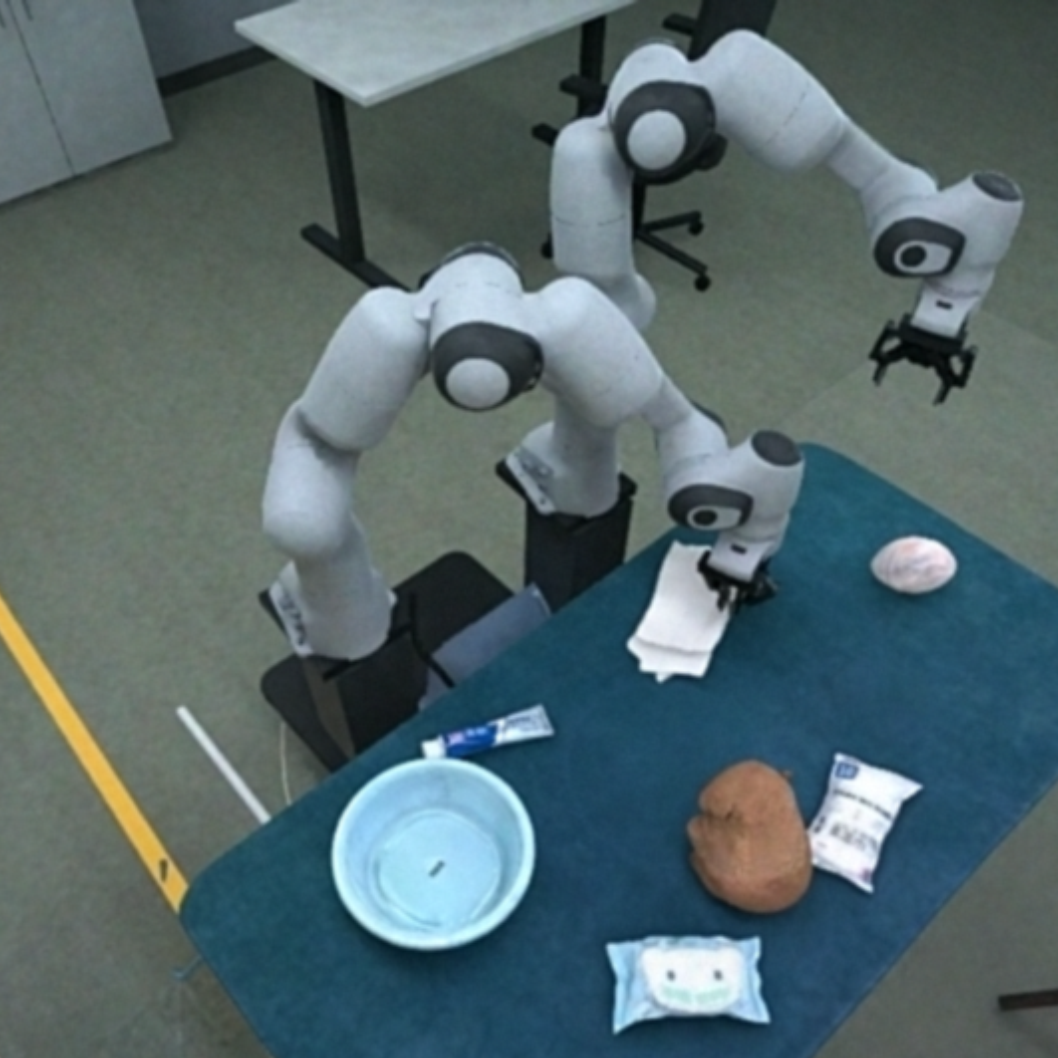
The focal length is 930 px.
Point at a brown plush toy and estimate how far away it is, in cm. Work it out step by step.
Position in the image: (748, 861)
Edge pixels: (728, 767), (765, 912)
Apparent size = √((765 − 728)² + (912 − 767)²) = 150 px
True size ≈ 19.4 cm
Distance from the camera = focal length × true size / apparent size = 930 × 19.4 / 150 = 120.3 cm
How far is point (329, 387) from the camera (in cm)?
107.0
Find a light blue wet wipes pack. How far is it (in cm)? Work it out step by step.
Position in the image: (640, 993)
Edge pixels: (616, 986), (759, 975)
Apparent size = √((759 − 616)² + (986 − 975)²) = 143 px
True size ≈ 18.1 cm
Distance from the camera = focal length × true size / apparent size = 930 × 18.1 / 143 = 117.7 cm
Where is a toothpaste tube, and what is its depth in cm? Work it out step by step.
Position in the image: (534, 726)
Edge pixels: (438, 745), (547, 719)
Apparent size = √((547 − 438)² + (745 − 719)²) = 112 px
True size ≈ 17.4 cm
Distance from the camera = focal length × true size / apparent size = 930 × 17.4 / 112 = 144.5 cm
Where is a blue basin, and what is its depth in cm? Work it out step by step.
Position in the image: (409, 827)
Edge pixels: (333, 853), (533, 853)
Apparent size = 533 − 333 = 200 px
True size ≈ 25.9 cm
Distance from the camera = focal length × true size / apparent size = 930 × 25.9 / 200 = 120.4 cm
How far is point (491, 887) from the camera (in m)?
1.258
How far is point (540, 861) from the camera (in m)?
1.284
